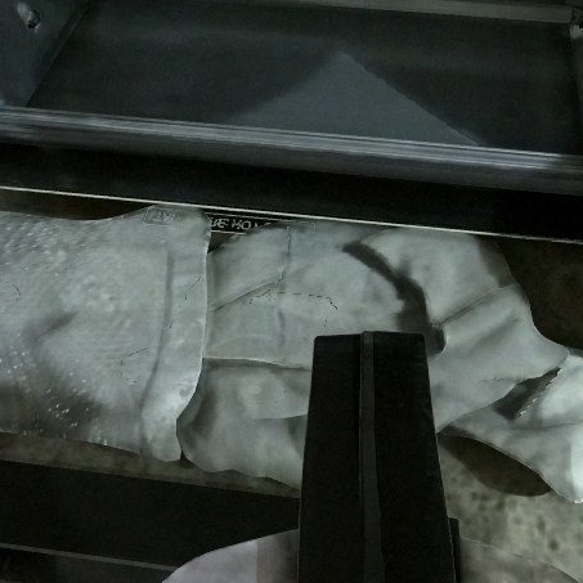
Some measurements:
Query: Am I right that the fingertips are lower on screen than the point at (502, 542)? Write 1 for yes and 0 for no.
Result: 0
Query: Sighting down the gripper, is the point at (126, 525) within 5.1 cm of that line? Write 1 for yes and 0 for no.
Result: 0
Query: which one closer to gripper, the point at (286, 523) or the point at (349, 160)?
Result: the point at (286, 523)
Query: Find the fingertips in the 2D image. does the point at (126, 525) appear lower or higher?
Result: lower
